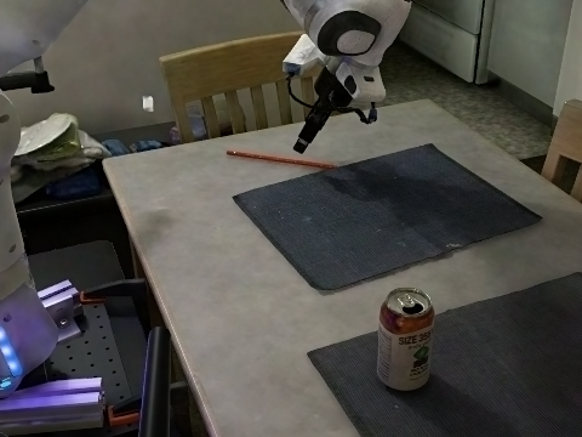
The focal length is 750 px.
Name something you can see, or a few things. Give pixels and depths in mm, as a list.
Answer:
- table mat (401,228): 1261 mm
- chair (200,81): 1629 mm

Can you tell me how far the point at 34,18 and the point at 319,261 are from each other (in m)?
0.584

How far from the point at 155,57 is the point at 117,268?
123.8 cm

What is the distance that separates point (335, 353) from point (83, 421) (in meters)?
0.332

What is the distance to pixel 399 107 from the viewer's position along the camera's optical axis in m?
1.692

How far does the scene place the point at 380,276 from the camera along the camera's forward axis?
3.788ft

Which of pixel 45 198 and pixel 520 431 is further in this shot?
pixel 45 198

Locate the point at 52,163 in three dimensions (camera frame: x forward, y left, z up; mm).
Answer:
(1971, 627, 145)

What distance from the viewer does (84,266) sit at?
122.7cm

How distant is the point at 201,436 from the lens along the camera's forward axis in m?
1.864

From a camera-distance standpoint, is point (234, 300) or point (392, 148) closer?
point (234, 300)

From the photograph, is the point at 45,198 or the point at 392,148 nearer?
the point at 392,148

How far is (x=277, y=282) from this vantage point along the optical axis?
1.146 m

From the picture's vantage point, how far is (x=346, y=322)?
3.488 feet

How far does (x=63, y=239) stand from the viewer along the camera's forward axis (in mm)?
2085

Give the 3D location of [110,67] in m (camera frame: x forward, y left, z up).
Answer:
(2.273, 0.546, 0.458)

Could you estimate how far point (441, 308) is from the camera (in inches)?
42.71

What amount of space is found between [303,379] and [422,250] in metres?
0.344
